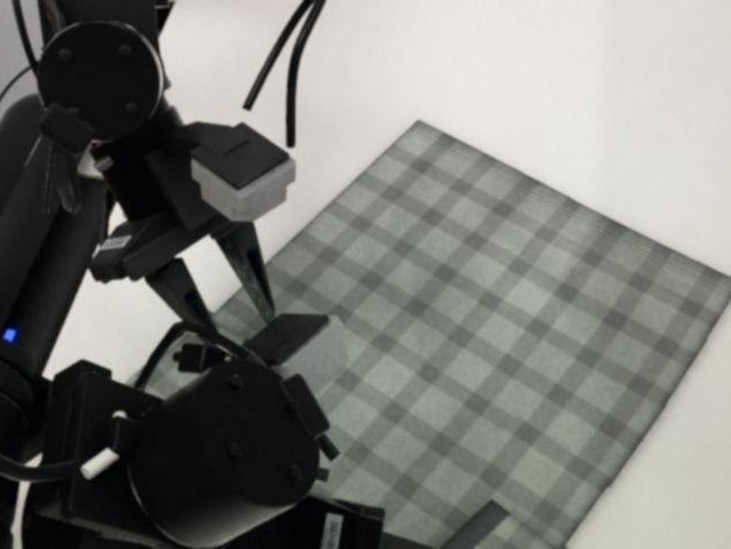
Tell me if the spot at pixel (563,366) is nearer to the camera than 50 cm. Return a boolean.
Answer: false
What is the distance between the spot at pixel (601,203) and the spot at pixel (415,508), measured point to point (cm)?
Answer: approx. 30.8 cm
Estimate the real-world distance between the spot at pixel (107,327) and the spot at pixel (528,470). Answer in cm.
Answer: approx. 31.5 cm
Estimate, in the real 3D scene, the distance from the spot at pixel (563,366) to the spot at pixel (474,233). Answer in cm.
Answer: approx. 13.3 cm
Estimate the camera's range to the spot at pixel (528,470). Answer in cm.
Answer: approx. 67.7 cm
Tell me: the spot at pixel (601,203) or the spot at pixel (486,474), which is nearer the camera?
Answer: the spot at pixel (486,474)
